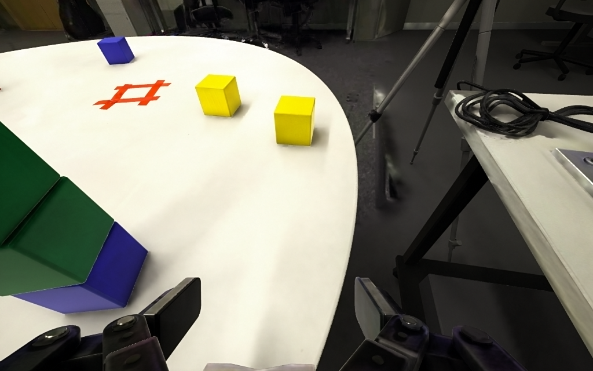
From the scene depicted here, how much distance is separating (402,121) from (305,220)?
5.713 feet

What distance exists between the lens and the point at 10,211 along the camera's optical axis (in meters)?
0.11

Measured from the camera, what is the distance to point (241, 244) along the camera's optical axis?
215mm

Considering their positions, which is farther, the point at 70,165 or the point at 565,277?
the point at 70,165

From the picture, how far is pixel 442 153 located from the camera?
142.1 centimetres

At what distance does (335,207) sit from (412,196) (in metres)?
1.11

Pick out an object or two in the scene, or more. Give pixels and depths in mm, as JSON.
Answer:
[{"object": "yellow block", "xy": [225, 99], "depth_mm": 354}, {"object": "green block", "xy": [72, 243], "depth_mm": 138}, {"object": "blue block", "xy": [107, 283], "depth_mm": 163}]

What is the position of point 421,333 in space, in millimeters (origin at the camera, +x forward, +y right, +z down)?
(74, 41, 49)

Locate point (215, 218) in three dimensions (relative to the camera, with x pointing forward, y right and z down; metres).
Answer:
(0.236, -0.085, 0.035)

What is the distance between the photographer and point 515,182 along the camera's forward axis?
266 millimetres

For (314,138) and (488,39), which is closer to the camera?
(314,138)

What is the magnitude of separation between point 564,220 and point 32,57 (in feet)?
3.87

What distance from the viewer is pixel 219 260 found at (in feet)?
0.67

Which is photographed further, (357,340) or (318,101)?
(357,340)

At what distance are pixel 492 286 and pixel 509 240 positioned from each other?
487mm

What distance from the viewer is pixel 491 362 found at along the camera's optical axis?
6.2 cm

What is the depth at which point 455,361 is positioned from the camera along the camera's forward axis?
0.228 feet

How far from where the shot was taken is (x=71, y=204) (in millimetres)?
141
